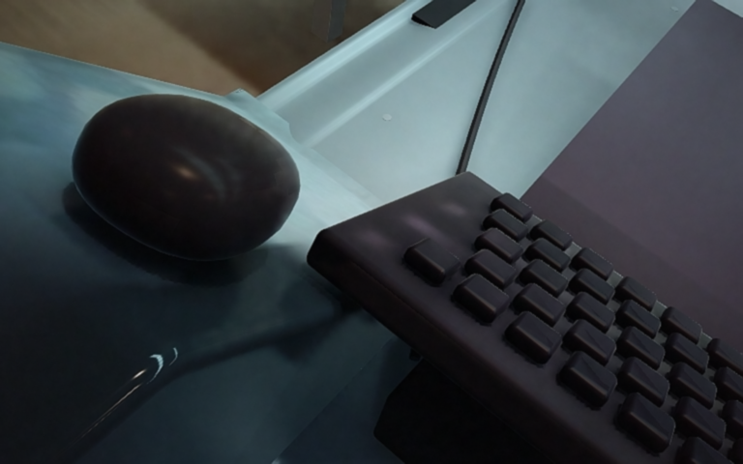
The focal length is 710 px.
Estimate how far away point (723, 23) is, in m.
0.40
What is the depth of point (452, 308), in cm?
20.9
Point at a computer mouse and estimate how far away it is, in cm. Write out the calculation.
Position in the image: (173, 151)
Endpoints: (84, 125), (283, 225)
Size in pixels = sqrt((283 - 84)^2 + (225 - 125)^2) = 223 px
Physical size ≈ 5.2 cm
Depth = focal length * physical size / size in pixels = 710 * 5.2 / 223 = 16.6 cm
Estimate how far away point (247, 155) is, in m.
0.17
